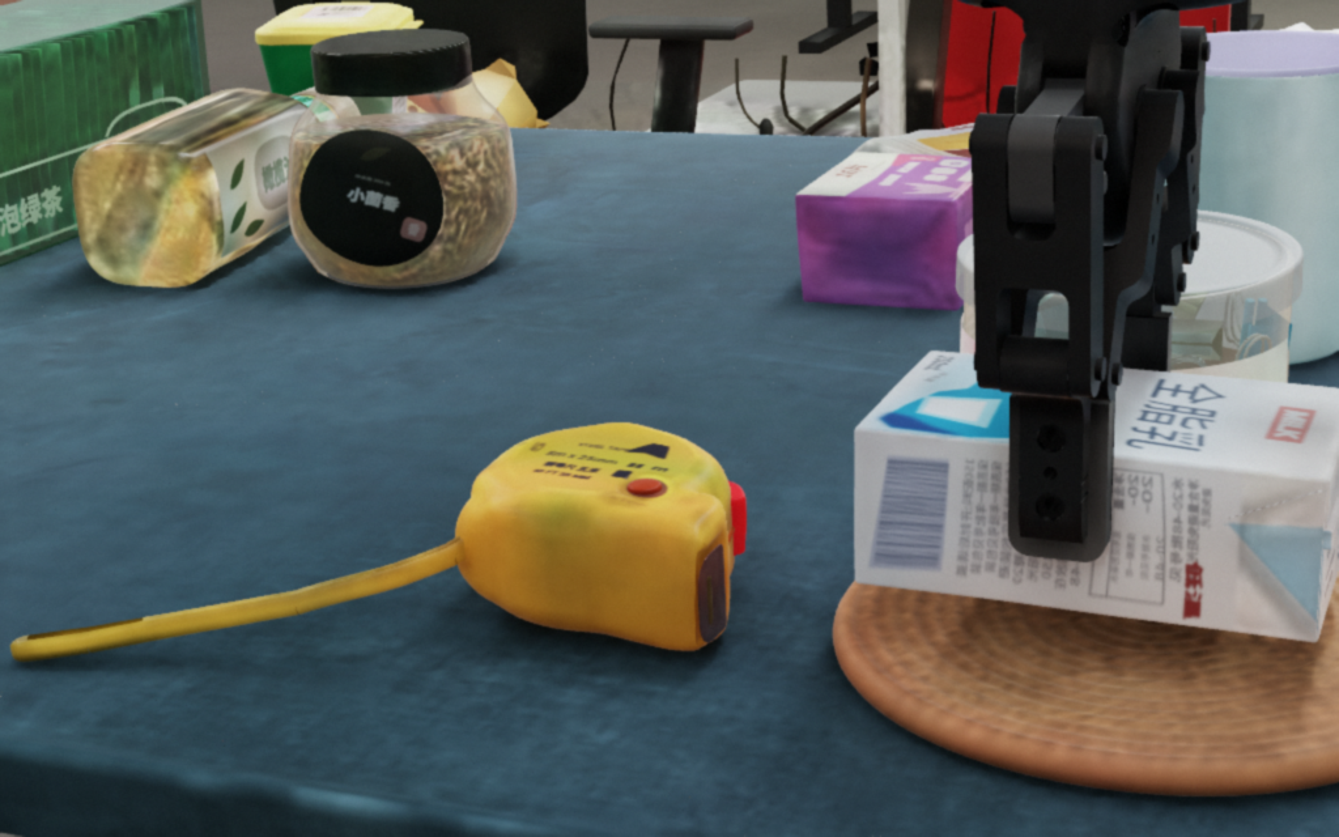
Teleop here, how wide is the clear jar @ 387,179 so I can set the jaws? 94 mm
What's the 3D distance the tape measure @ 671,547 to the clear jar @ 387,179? 369 mm
